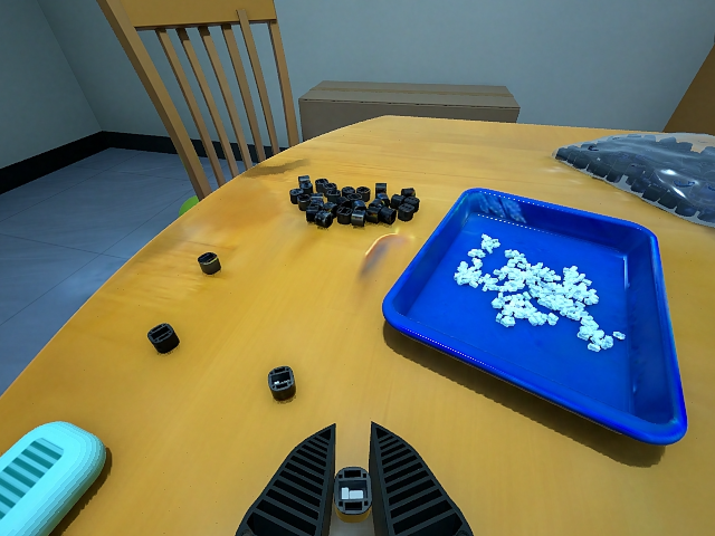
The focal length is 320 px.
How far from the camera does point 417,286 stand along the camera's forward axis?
247 mm

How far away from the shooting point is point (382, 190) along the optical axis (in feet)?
1.218

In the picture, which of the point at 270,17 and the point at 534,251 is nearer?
the point at 534,251

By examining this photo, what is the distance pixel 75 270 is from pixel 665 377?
6.236ft

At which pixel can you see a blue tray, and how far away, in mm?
[558,364], 206 mm

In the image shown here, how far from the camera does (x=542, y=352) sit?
0.213 metres

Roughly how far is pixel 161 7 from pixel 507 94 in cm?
141.8

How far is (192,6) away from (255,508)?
1.012 metres

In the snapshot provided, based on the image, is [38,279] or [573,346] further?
[38,279]

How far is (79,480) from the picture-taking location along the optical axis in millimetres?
145

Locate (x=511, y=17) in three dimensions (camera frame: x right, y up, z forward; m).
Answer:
(0.720, 1.173, 1.508)

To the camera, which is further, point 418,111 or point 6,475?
point 418,111

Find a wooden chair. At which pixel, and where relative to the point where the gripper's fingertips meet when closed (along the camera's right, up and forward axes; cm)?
[156,20], offset (-44.8, 63.0, 58.1)

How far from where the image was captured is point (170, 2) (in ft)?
2.352

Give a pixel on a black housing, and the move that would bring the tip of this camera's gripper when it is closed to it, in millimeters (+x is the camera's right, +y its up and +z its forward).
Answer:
(354,480), offset (1, -10, -3)

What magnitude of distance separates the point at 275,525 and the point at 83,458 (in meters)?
0.123

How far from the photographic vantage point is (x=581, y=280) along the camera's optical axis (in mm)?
266

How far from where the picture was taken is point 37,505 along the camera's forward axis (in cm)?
13.4

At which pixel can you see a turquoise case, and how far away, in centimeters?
(35,498), 13.4 centimeters

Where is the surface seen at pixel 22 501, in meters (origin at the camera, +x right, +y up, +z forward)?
(-0.143, -0.100, 0.133)

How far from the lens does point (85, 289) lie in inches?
52.13
